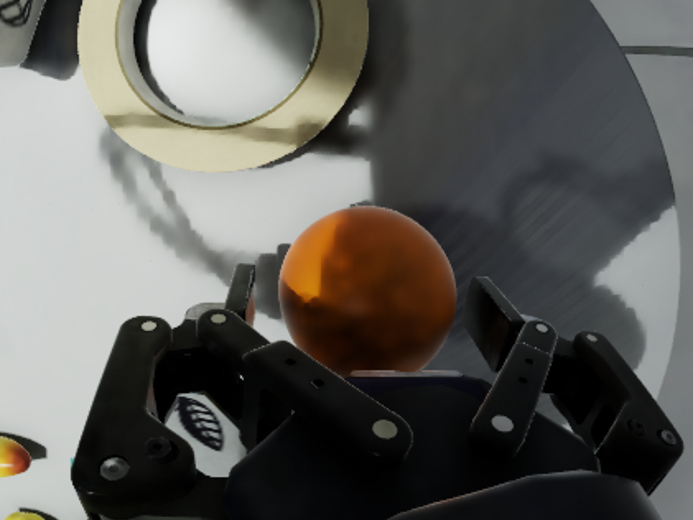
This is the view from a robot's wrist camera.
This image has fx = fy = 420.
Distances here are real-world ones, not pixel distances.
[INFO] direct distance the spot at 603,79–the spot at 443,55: 9.0 centimeters.
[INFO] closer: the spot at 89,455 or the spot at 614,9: The spot at 89,455.
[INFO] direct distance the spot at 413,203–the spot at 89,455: 16.1 centimeters.
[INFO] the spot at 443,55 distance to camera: 16.2 centimeters.
